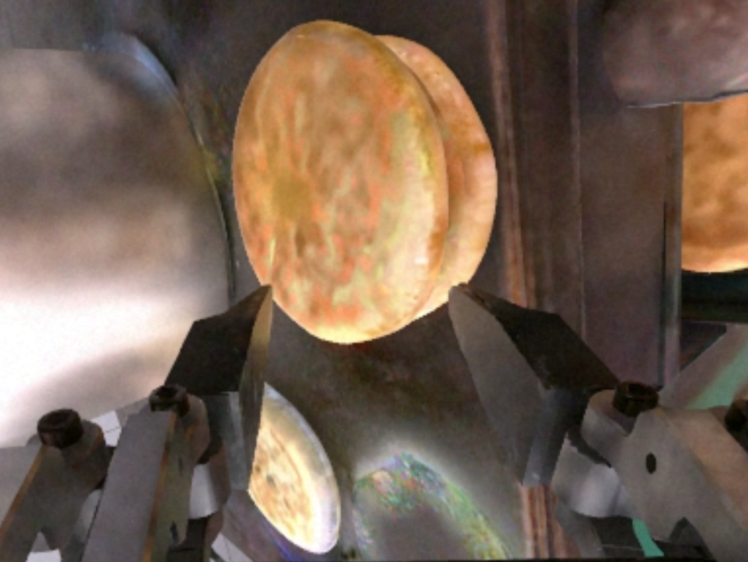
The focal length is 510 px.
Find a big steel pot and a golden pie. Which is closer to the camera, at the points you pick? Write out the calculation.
Big steel pot: at (61, 192), depth ≈ 28.5 cm
Golden pie: at (361, 210), depth ≈ 17.3 cm
Depths: 17.3 < 28.5
Closer: golden pie
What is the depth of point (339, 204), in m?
0.180
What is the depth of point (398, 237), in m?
0.165
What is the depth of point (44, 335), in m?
0.292
